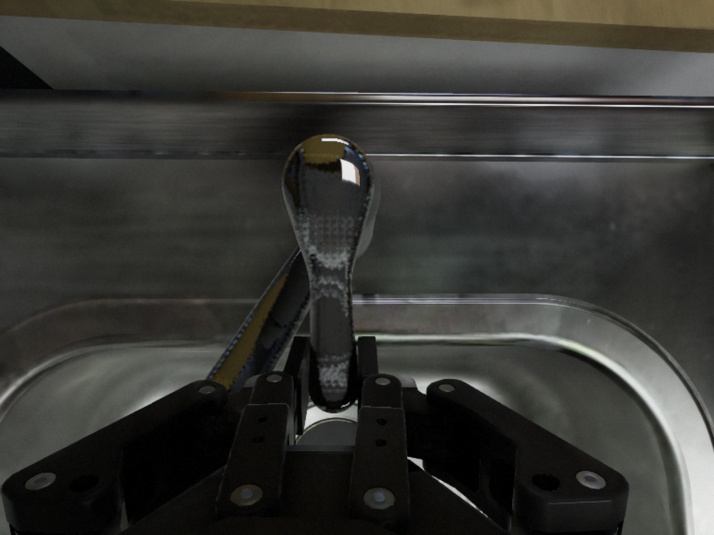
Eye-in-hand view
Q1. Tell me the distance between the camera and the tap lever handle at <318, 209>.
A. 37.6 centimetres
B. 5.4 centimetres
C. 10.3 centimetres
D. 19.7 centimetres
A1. D.

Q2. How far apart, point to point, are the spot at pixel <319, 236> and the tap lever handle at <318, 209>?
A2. 1.1 centimetres

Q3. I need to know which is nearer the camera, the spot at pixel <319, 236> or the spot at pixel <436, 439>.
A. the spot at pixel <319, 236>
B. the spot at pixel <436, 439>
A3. B.

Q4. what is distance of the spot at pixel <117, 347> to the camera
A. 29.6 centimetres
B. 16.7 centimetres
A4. A.

